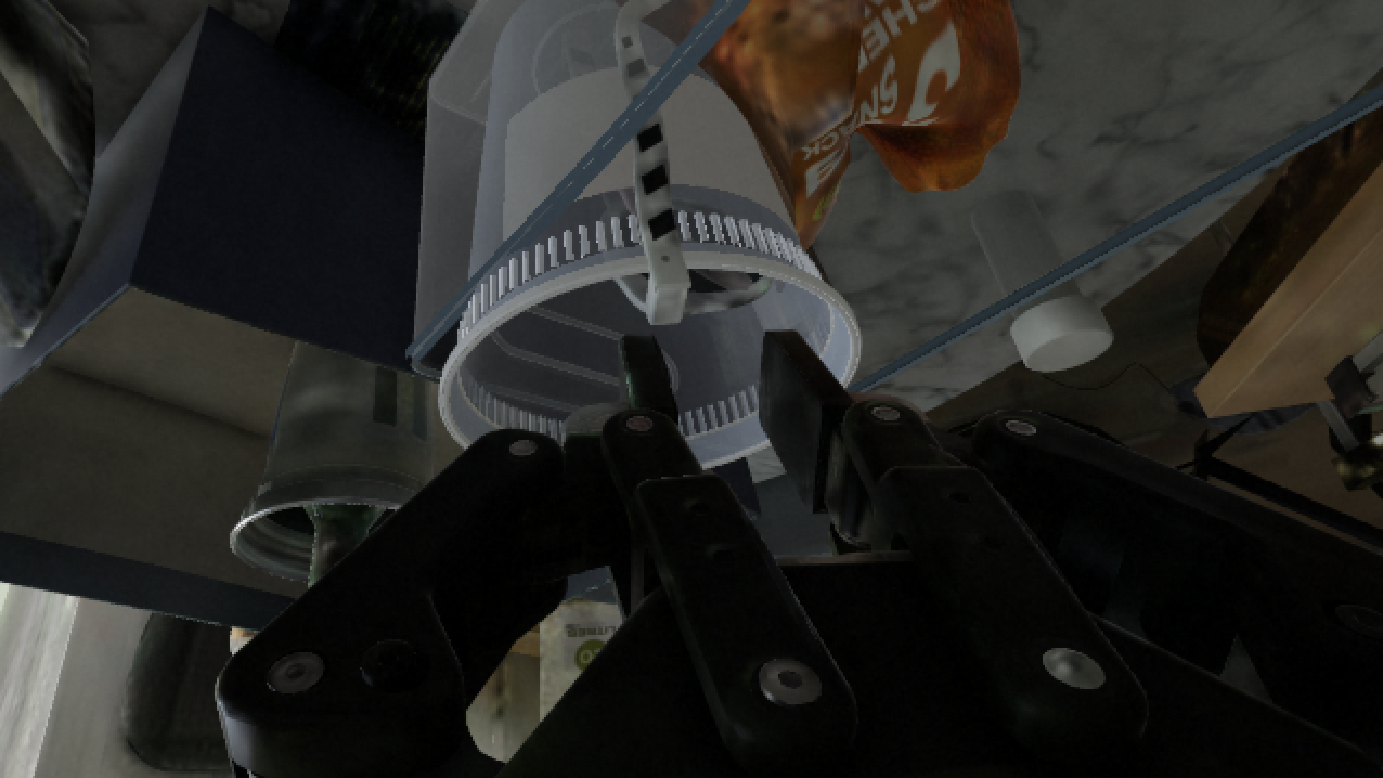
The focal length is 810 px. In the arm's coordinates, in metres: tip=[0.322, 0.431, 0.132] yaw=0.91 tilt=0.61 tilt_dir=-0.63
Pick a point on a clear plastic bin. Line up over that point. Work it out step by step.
Clear plastic bin: at (562, 94)
Spot straight below the gripper: (678, 222)
Offset right in the image ≈ -0.025 m
Offset up in the image ≈ 0.010 m
Image right, in the arm's axes = (cos(yaw), sin(yaw)) = (cos(0.91), sin(0.91)) = (0.614, 0.790)
Image up, in the arm's axes = (-sin(yaw), cos(yaw)) = (-0.790, 0.614)
Move = offset right * image right + offset up * image up = -0.025 * (0.614, 0.790) + 0.010 * (-0.790, 0.614) = (-0.023, -0.014) m
Target = tip + move = (0.322, 0.431) + (-0.023, -0.014) = (0.299, 0.417) m
Length of the move = sqrt((-0.023)^2 + (-0.014)^2) = 0.027 m
Already lined up (within 0.02 m)? 0.027 >= 0.02, so no
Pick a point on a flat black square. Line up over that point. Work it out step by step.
Flat black square: at (382, 55)
Spot straight below the gripper: (678, 222)
Offset right in the image ≈ -0.087 m
Offset up in the image ≈ -0.048 m, after correcting for the viewing angle (in raw pixels, the point is above the landing spot)
Image right, in the arm's axes = (cos(yaw), sin(yaw)) = (cos(0.91), sin(0.91)) = (0.614, 0.790)
Image up, in the arm's axes = (-sin(yaw), cos(yaw)) = (-0.790, 0.614)
Move = offset right * image right + offset up * image up = -0.087 * (0.614, 0.790) + (-0.048) * (-0.790, 0.614) = (-0.015, -0.098) m
Target = tip + move = (0.322, 0.431) + (-0.015, -0.098) = (0.307, 0.333) m
Length of the move = sqrt((-0.015)^2 + (-0.098)^2) = 0.099 m
Already lined up (within 0.02 m)? 0.099 >= 0.02, so no
